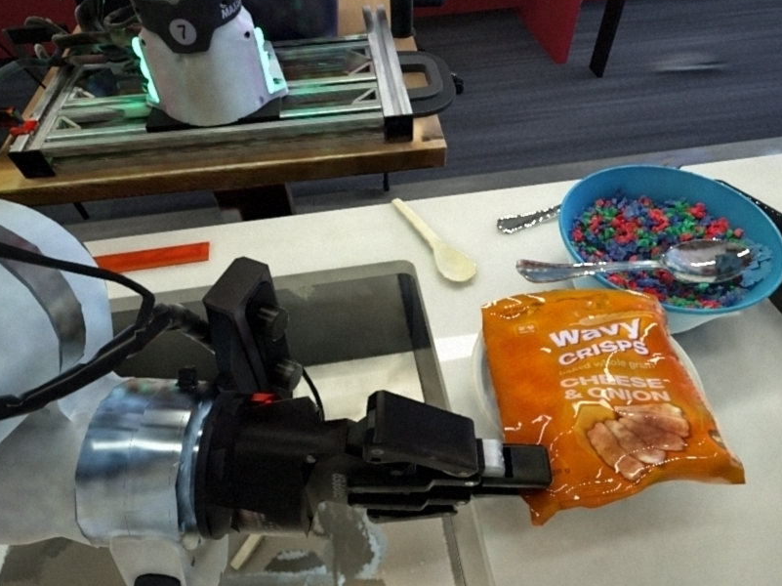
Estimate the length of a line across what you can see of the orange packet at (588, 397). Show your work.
True span ≈ 11.8 cm
Edge pixels: (499, 416), (692, 376)
Span in the image = √((692 − 499)² + (416 − 376)²) = 197 px
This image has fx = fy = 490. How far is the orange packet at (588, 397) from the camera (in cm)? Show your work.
Distance = focal length × true span ÷ span in the image = 490 × 11.8 ÷ 197 = 29.4 cm
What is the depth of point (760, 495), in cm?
34.0
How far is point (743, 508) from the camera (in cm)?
33.5
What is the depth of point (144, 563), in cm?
23.9
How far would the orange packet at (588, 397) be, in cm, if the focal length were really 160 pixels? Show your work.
Distance = focal length × true span ÷ span in the image = 160 × 11.8 ÷ 197 = 9.6 cm
